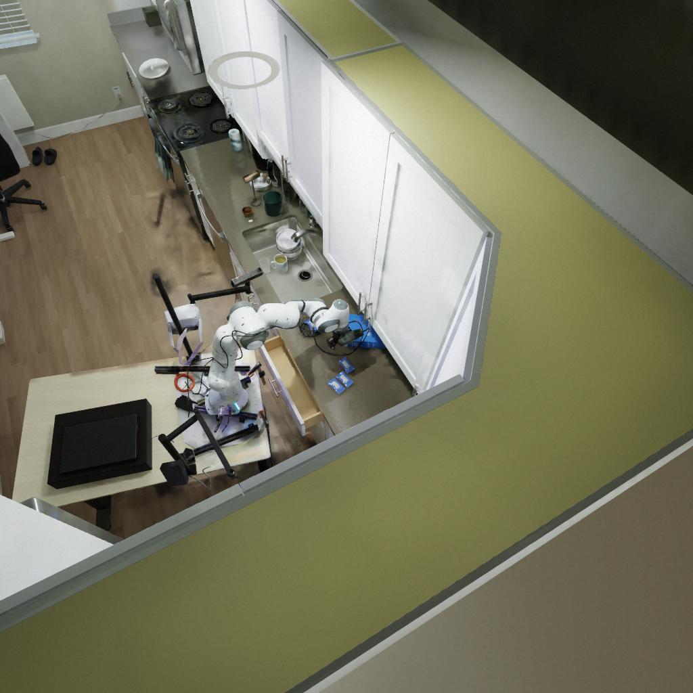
> Please verify whether the lens is less than 4 meters from the cabinet door near 346,140. Reply YES or NO.
YES
> Please verify whether the lens is less than 1 meter from the flat black box near 120,433. Reply YES or NO.
NO
> Please verify whether the lens is less than 0.3 meters from the spot at 308,685. Reply YES or NO.
NO
> Please verify whether the lens is less than 0.3 meters from the spot at 592,434. Reply YES or NO.
NO
> Please verify whether the lens is less than 0.51 meters from the spot at 593,150. Reply YES or NO.
NO
> Please verify whether the lens is less than 1 meter from the spot at 113,488. Reply YES or NO.
NO
